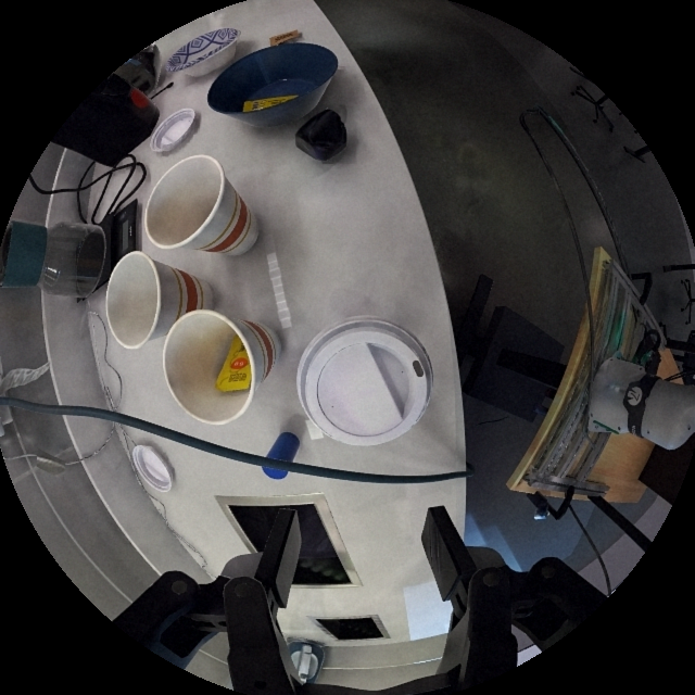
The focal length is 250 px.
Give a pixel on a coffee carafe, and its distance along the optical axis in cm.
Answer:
(77, 269), 19.3 cm

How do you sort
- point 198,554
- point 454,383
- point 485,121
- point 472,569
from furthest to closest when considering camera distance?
1. point 485,121
2. point 198,554
3. point 454,383
4. point 472,569

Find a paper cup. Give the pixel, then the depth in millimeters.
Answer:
[197,374], 203 millimeters

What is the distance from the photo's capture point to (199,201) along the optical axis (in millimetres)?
202

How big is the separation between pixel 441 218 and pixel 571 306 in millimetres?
1008

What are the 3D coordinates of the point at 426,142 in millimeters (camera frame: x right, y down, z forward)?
(439, -1141, 1011)

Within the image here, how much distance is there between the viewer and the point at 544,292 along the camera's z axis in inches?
43.19

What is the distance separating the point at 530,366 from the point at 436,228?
2.552ft

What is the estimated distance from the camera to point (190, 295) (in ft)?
0.69

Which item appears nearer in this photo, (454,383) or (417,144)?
(454,383)

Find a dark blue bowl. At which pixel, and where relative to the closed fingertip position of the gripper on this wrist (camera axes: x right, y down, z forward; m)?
[260, 78], offset (-0.141, -0.488, 0.115)

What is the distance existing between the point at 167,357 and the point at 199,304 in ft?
0.28

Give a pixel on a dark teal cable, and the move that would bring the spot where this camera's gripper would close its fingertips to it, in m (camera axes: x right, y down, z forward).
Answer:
(114,415), offset (-0.194, -0.020, 0.045)

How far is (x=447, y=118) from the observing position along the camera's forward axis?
0.97m

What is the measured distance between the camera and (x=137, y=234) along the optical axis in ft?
0.84

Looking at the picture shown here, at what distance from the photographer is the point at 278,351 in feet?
0.85

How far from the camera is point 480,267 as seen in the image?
1100 mm

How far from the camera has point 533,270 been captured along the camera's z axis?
1084 mm

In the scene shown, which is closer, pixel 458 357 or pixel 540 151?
pixel 540 151

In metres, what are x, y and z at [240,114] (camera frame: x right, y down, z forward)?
(-0.123, -0.268, 0.178)

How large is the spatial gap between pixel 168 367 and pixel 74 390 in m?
0.33

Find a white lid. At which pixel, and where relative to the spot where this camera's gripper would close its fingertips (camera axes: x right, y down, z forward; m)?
(337, 389), offset (-0.012, -0.049, 0.062)
